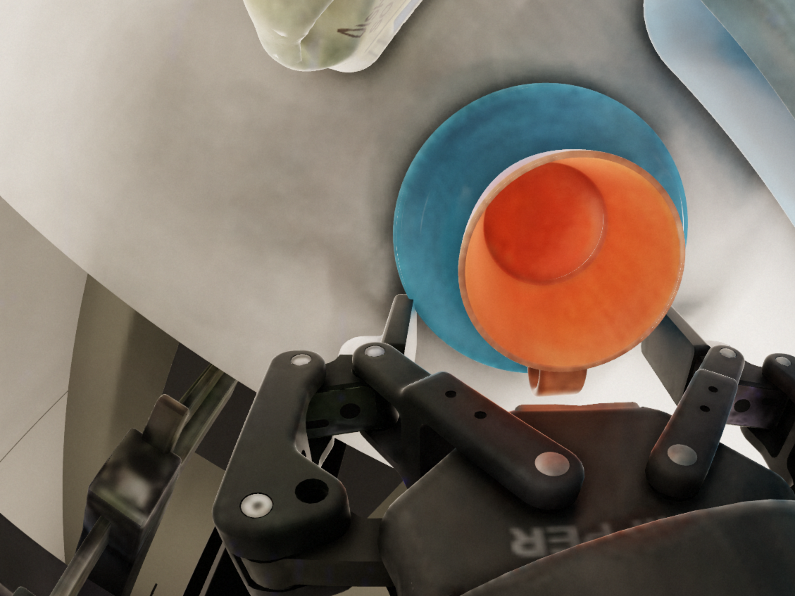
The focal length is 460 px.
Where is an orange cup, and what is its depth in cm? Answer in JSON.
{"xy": [552, 288], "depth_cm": 15.0}
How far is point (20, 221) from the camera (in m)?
0.586
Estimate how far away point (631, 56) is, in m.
0.132
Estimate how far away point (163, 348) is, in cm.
103.0
